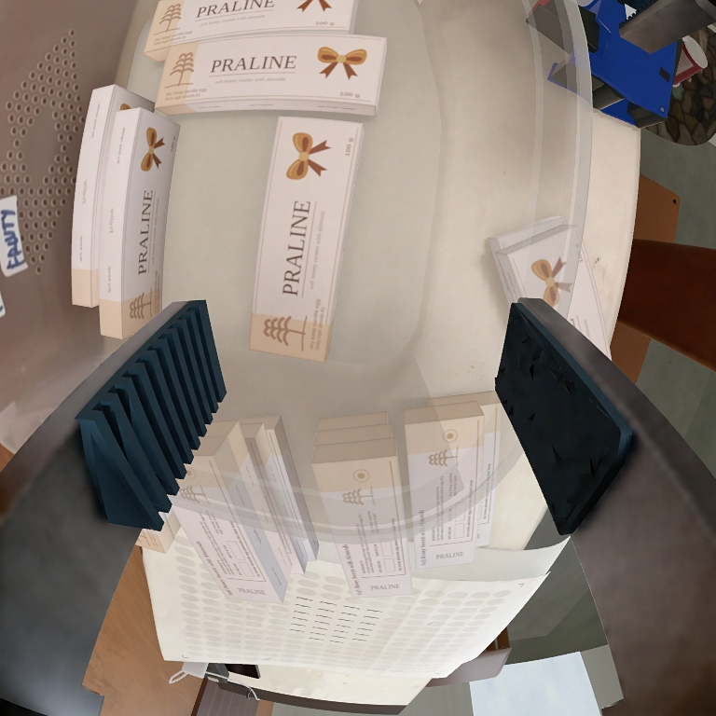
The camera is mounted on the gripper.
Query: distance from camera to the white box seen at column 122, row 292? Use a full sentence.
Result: The white box seen at column 122, row 292 sits 193 mm from the camera.
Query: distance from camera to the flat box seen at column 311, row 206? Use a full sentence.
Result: The flat box seen at column 311, row 206 sits 196 mm from the camera.
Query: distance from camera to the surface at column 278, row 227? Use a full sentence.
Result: The surface at column 278, row 227 sits 201 mm from the camera.
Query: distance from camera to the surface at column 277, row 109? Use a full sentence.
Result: The surface at column 277, row 109 sits 192 mm from the camera.
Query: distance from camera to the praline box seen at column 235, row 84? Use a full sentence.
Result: The praline box seen at column 235, row 84 sits 169 mm from the camera.
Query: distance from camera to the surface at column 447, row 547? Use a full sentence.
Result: The surface at column 447, row 547 sits 258 mm from the camera.
